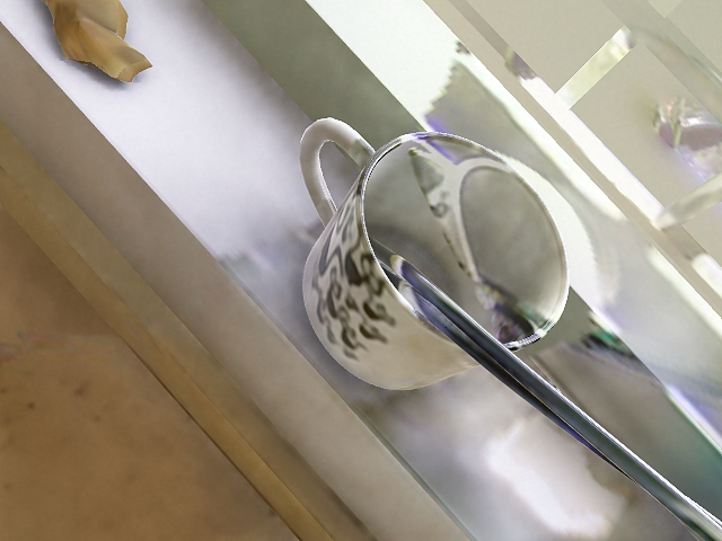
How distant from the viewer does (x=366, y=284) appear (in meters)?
0.261

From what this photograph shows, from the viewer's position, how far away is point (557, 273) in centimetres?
28.8

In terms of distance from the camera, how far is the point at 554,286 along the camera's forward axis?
287 mm

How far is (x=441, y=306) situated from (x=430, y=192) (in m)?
0.099

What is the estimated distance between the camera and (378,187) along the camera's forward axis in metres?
0.318

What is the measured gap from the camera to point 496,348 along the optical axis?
0.224 metres

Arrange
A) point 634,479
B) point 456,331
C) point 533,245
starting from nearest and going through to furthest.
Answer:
1. point 634,479
2. point 456,331
3. point 533,245

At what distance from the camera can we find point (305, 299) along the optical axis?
324 mm

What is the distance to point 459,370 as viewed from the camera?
0.287 meters

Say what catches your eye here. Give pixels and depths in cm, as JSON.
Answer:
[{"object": "chopstick", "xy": [410, 293], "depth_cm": 25.2}]

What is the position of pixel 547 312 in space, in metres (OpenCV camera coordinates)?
(0.077, 0.017, 0.279)

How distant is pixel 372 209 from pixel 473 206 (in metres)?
0.050

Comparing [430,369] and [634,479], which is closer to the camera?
[634,479]

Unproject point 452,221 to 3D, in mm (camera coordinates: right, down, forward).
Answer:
(46, -25, 339)

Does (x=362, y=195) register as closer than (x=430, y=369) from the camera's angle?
Yes

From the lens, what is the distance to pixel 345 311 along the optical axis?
28.6 cm

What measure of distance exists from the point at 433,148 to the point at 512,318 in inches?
3.33

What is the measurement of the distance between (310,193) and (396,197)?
0.140 feet
